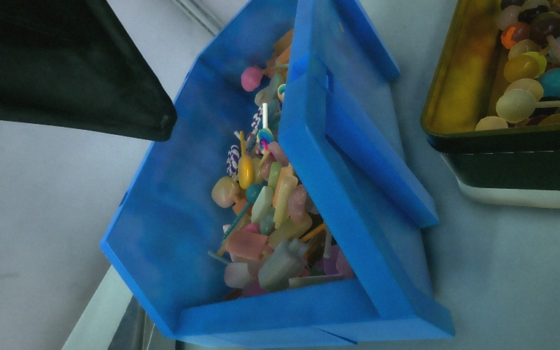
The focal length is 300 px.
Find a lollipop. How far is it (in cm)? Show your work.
Location: (515, 111)
Edges: (522, 89), (531, 114)
Apparent span = √((531 - 522)² + (114 - 89)²) = 27 px
True span ≈ 1.1 cm
Distance = focal length · true span / apparent span = 300 · 1.1 / 27 = 12.2 cm
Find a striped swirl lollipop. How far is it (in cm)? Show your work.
Location: (230, 167)
Edges: (230, 176), (235, 145)
Apparent span = √((235 - 230)² + (176 - 145)²) = 31 px
True span ≈ 2.5 cm
Distance = focal length · true span / apparent span = 300 · 2.5 / 31 = 24.2 cm
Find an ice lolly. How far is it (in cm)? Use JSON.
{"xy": [285, 286], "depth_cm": 14.7}
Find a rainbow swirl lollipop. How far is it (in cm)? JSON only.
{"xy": [262, 134], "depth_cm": 20.2}
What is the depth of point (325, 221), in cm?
9.0
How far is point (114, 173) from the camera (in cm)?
55.8
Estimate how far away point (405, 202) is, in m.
0.14
